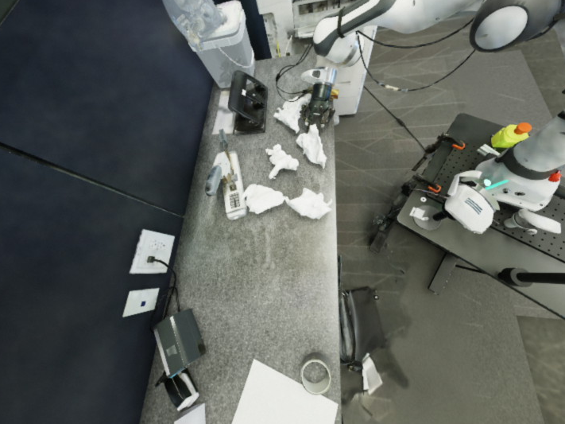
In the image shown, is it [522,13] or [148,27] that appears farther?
[148,27]

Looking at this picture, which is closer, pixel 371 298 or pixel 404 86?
pixel 371 298

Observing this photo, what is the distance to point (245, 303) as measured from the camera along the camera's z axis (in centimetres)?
68.7

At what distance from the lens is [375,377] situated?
125.5 centimetres

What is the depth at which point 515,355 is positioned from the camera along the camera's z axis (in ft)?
3.816

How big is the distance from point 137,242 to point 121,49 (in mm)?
577

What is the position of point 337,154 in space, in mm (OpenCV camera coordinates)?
(498, -524, 1727)

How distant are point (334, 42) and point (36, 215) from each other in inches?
33.74

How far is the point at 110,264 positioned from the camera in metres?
0.542

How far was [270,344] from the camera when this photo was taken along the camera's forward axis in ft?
2.094

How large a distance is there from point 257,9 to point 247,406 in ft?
8.944

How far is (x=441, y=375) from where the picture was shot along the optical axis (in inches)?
47.27

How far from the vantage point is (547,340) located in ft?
3.809

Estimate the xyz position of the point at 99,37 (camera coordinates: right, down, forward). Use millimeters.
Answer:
(-485, -464, 495)

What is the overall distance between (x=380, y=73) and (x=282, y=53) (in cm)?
120.2

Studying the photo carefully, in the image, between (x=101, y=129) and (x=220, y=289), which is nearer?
(x=101, y=129)

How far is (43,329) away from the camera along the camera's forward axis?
1.359ft
